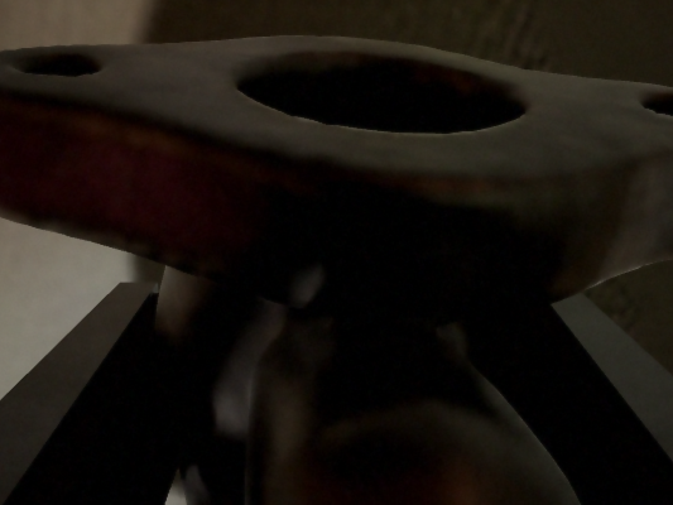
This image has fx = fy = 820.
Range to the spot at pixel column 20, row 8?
About 16.3 cm.

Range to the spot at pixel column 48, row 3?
About 16.4 cm.

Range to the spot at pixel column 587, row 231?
About 4.3 cm.

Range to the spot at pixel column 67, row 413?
About 5.4 cm.

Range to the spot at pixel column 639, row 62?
About 18.0 cm.

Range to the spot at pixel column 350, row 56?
About 6.2 cm.

